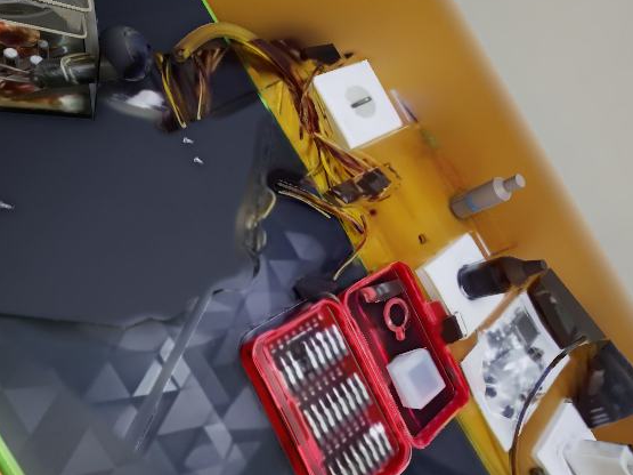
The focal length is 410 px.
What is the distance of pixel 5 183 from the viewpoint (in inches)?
11.47

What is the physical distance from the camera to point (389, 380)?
0.405 m

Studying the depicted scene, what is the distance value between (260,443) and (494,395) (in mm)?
285

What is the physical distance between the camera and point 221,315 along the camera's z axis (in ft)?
1.126

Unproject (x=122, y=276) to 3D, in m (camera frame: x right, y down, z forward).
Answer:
(-0.148, 0.030, 0.313)

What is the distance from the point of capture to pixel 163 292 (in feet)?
1.066

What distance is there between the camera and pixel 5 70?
0.998 ft

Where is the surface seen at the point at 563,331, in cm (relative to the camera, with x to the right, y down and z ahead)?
(32.3, 12.3, 54.5)

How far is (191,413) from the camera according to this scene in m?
0.310

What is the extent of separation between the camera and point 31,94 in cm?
30.9

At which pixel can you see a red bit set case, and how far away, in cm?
(311, 418), 34.6 cm

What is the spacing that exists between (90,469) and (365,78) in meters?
0.466

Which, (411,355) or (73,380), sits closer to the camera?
(73,380)

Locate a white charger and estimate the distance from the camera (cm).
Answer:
(597, 467), 45.2 cm

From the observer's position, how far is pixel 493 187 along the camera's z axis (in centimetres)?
49.0

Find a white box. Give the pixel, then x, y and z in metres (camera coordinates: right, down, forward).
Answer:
(548, 443), at (0.267, 0.238, 0.481)

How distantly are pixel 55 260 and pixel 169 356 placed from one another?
0.108 meters

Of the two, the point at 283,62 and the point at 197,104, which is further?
the point at 283,62

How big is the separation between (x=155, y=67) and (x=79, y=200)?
0.147 meters

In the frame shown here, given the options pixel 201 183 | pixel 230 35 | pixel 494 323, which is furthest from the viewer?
pixel 494 323
